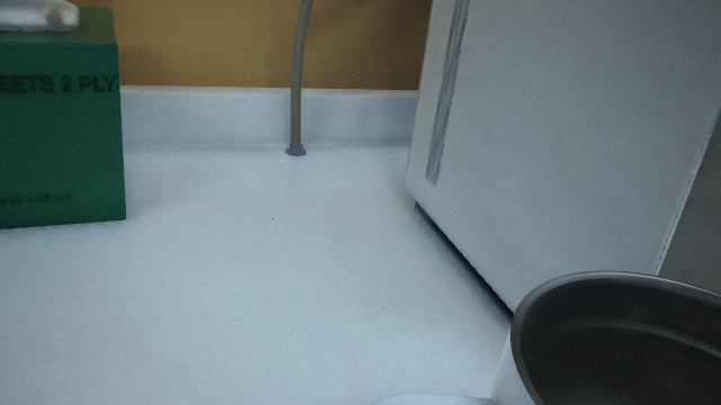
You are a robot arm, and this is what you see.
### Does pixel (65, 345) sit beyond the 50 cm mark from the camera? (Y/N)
N.

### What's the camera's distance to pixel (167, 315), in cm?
Looks like 32.7 cm.

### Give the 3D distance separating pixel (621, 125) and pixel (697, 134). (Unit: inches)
approx 1.5 in

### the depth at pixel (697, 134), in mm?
Estimated at 220 mm.

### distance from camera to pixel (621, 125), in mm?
Depth: 255 mm.

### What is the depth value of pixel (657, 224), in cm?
Somewhere near 23.9 cm.

